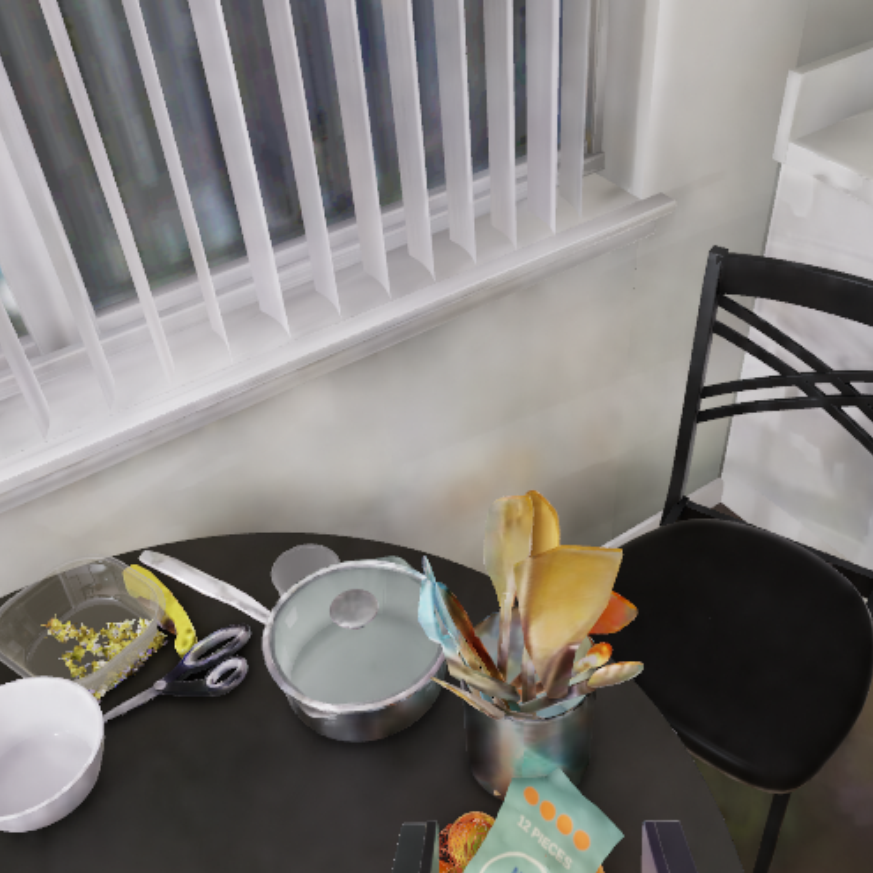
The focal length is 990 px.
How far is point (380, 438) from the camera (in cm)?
154.0
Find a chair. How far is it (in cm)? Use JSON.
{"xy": [731, 679], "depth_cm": 142.8}
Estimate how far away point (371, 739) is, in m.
1.050
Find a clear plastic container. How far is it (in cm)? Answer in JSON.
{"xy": [85, 646], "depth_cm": 113.6}
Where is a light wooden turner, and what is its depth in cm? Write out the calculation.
Pixel: (508, 537)
Opposite edges: (498, 668), (511, 495)
Size in the image = √((511 - 498)² + (668 - 495)²) = 173 px
Actual size ≈ 17.1 cm
Distance from the camera = focal length × actual size / size in the image = 990 × 17.1 / 173 = 97.9 cm
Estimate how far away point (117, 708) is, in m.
1.083
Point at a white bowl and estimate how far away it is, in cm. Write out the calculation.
Pixel: (25, 736)
Opposite edges: (15, 680), (15, 831)
Size in the image = 831 - 680 = 151 px
Actual size ≈ 15.6 cm
Distance from the camera = focal length × actual size / size in the image = 990 × 15.6 / 151 = 102.3 cm
